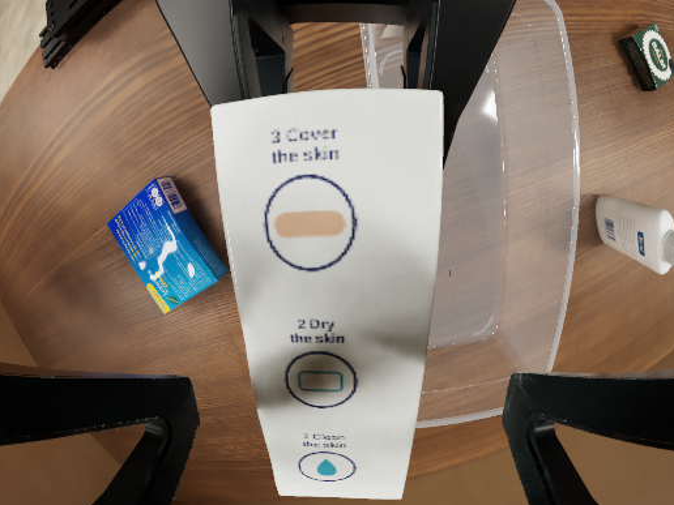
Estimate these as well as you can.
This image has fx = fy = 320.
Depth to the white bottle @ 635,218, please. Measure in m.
~0.191 m.
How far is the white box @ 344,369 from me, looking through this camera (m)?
~0.060 m.
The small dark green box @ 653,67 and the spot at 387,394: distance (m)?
~0.411 m.
